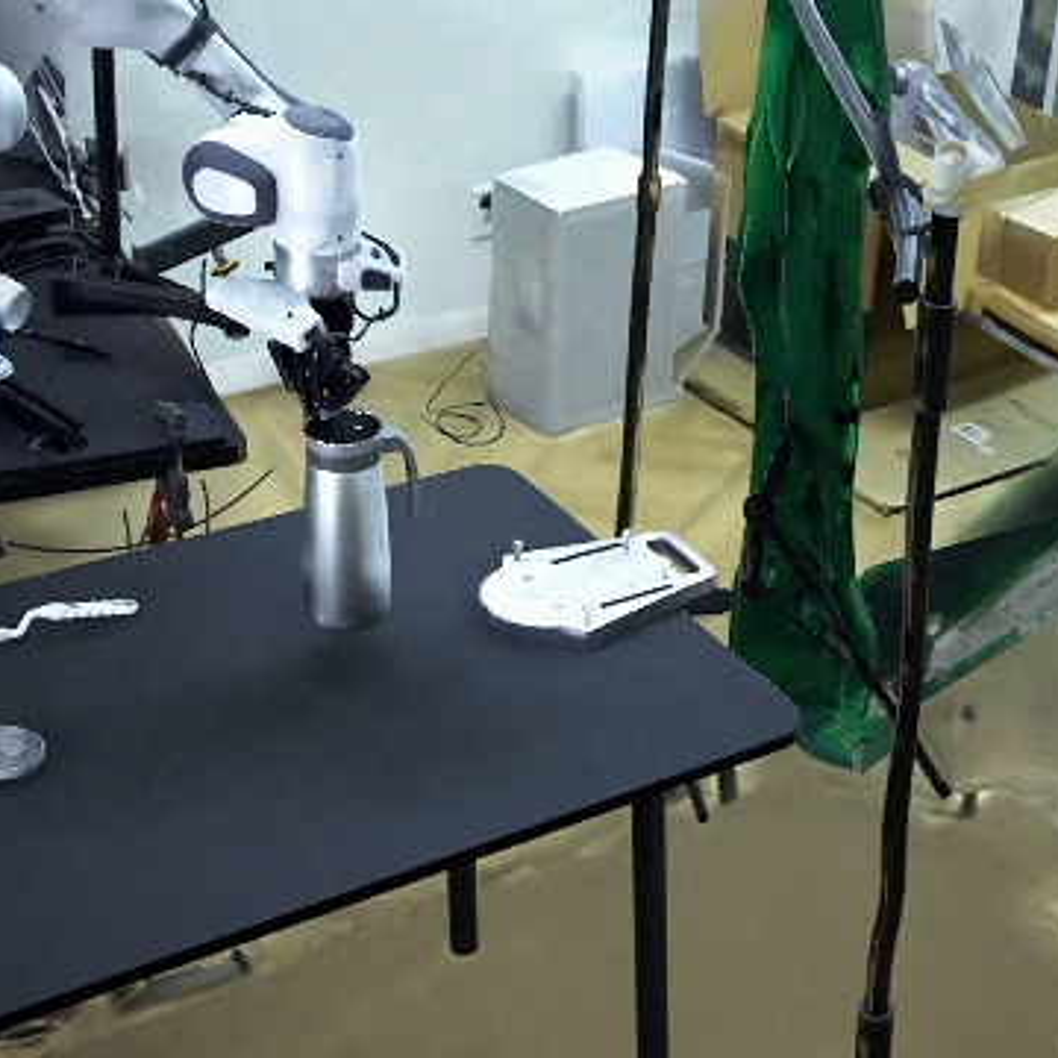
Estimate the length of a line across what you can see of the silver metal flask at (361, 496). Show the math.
Actual size ≈ 24.0 cm
Opposite edges: (361, 409), (361, 628)
Size in the image = 628 - 409 = 219 px
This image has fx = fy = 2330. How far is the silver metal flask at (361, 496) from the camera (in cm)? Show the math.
Depth = focal length * actual size / size in the image = 2330 * 24.0 / 219 = 255.3 cm
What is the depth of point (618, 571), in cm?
274.6
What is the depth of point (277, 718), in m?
2.468
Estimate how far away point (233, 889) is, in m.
2.223
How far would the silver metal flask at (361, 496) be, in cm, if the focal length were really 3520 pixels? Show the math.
Depth = focal length * actual size / size in the image = 3520 * 24.0 / 219 = 385.8 cm
